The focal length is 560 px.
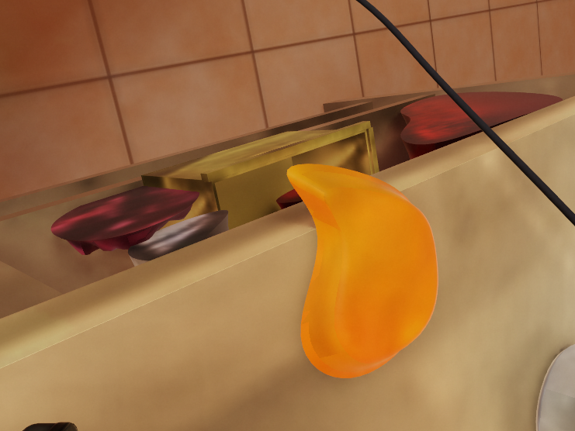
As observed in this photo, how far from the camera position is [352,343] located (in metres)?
0.21

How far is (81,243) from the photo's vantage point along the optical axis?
572 millimetres

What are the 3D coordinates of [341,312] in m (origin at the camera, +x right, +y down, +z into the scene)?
(0.020, 0.036, 0.209)

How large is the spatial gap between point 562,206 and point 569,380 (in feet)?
0.60

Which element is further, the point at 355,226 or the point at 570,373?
the point at 570,373

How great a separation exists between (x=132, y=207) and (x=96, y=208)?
0.195 feet

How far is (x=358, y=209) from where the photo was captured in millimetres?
215

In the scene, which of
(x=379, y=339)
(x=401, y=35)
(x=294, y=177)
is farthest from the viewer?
(x=401, y=35)

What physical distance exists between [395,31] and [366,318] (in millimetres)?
133

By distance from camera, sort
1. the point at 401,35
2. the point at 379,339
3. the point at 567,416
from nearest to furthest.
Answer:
the point at 379,339 < the point at 401,35 < the point at 567,416

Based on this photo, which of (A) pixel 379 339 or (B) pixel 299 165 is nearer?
(B) pixel 299 165

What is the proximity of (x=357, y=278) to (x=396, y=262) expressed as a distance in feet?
0.07

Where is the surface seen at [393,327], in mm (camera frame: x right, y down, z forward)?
(44, 46, 233)

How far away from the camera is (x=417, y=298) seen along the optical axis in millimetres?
239

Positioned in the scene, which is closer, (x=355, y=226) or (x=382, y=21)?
(x=355, y=226)

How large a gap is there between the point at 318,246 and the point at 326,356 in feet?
0.14

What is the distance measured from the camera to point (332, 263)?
0.21 metres

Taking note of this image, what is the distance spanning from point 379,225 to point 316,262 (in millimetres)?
29

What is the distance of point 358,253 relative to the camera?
21.5 centimetres

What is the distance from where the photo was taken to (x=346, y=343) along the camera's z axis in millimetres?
211

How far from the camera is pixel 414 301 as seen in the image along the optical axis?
238 mm

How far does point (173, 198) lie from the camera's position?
26.14 inches

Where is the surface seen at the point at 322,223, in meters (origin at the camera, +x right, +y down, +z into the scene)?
(0.013, 0.003, 0.212)
